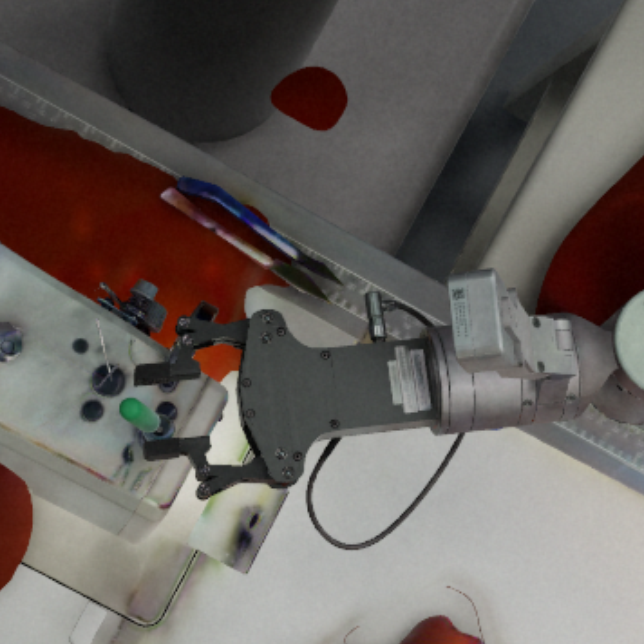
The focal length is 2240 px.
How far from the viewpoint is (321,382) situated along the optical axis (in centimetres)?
114.1

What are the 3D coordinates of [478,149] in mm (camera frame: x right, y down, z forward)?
(160, -176, 2290)

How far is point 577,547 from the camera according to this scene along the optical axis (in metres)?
1.469

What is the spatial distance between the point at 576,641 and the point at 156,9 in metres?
0.593

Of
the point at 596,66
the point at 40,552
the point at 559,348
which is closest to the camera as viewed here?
the point at 559,348

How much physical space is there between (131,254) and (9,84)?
0.138 meters

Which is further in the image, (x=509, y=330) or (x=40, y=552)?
(x=40, y=552)

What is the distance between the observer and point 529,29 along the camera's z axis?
2322 mm

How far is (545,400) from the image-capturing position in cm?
114.5

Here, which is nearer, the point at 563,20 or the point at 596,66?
the point at 596,66

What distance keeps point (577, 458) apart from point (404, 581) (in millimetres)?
144

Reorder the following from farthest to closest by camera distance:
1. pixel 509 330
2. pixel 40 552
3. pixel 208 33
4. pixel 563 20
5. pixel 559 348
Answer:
1. pixel 563 20
2. pixel 208 33
3. pixel 40 552
4. pixel 559 348
5. pixel 509 330

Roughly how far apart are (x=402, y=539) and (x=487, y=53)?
2.340 feet

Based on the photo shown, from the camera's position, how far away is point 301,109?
4.946 ft

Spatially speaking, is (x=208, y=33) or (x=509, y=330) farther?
(x=208, y=33)

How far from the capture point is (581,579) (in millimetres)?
1465

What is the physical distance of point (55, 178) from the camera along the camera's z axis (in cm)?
143.4

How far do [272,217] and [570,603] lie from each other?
0.320 m

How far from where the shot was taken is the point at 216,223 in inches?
57.04

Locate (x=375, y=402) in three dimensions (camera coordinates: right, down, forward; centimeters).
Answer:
(2.7, 4.1, 114.2)

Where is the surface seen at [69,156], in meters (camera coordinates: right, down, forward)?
(-0.162, -0.106, 1.444)

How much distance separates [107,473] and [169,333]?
9.61 inches

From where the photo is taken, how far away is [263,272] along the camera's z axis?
145.9cm
